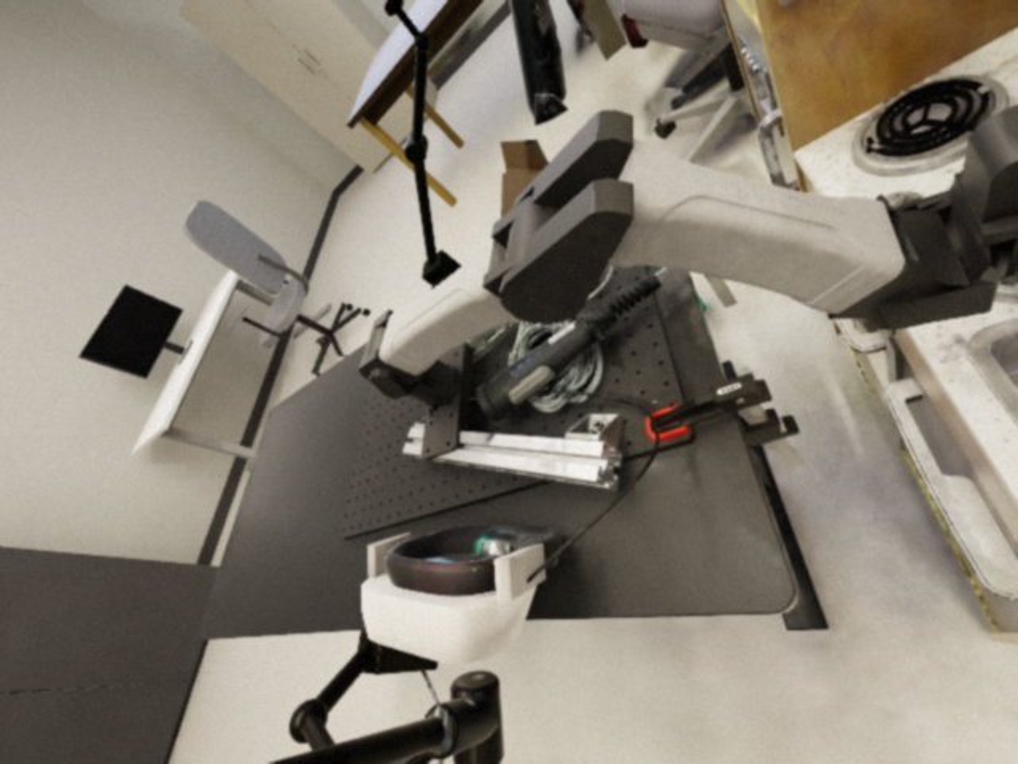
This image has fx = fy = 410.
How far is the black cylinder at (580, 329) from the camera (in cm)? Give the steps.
Actual size ~ 24.6 cm
Opposite edges: (482, 410), (650, 273)
Size in the image = sqrt((650 - 482)**2 + (410 - 273)**2) = 217 px
Depth = focal length * actual size / size in the image = 410 * 24.6 / 217 = 46.5 cm
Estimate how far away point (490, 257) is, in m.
0.333
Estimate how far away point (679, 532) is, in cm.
36.5
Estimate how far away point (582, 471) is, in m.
0.394
